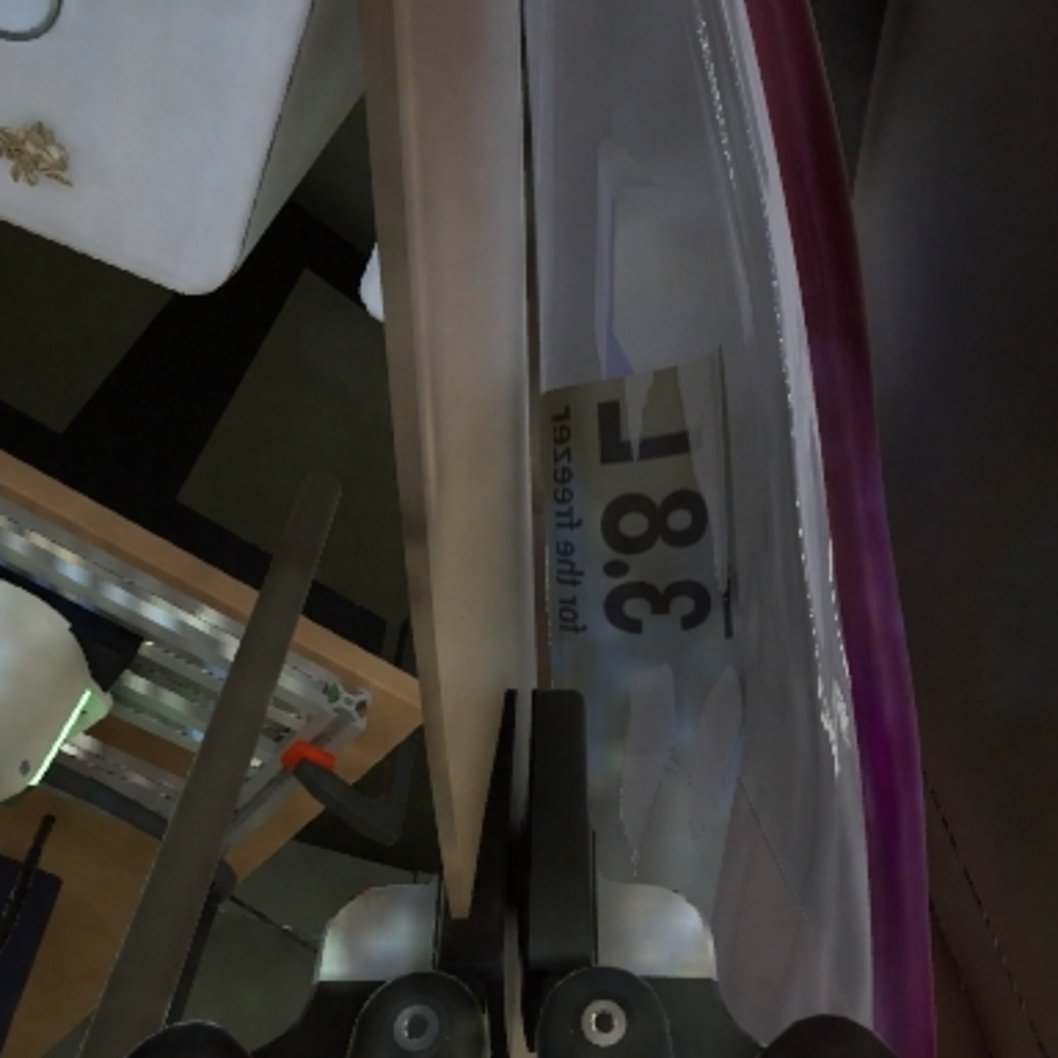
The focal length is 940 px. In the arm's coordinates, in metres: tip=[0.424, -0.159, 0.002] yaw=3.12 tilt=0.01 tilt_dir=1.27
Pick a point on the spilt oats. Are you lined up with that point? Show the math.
Spilt oats: pixel (37, 136)
Going straight down, the gripper lands at: (543, 435)
Offset right in the picture: about -0.228 m
Offset up in the picture: about -0.015 m (measured in the arm's xy plane; from this camera angle, the point appears above the landing spot)
Picture right, in the arm's axes = (cos(yaw), sin(yaw)) = (cos(3.12), sin(3.12)) = (-1.000, 0.022)
Picture up, in the arm's axes = (-sin(yaw), cos(yaw)) = (-0.022, -1.000)
Move = offset right * picture right + offset up * picture up = -0.228 * (-1.000, 0.022) + (-0.015) * (-0.022, -1.000) = (0.228, 0.010) m
Goal = tip + move = (0.424, -0.159) + (0.228, 0.010) = (0.652, -0.149) m
Length of the move = sqrt(0.228^2 + 0.010^2) = 0.228 m
Lined up (within 0.02 m)? 0.228 >= 0.02, so no
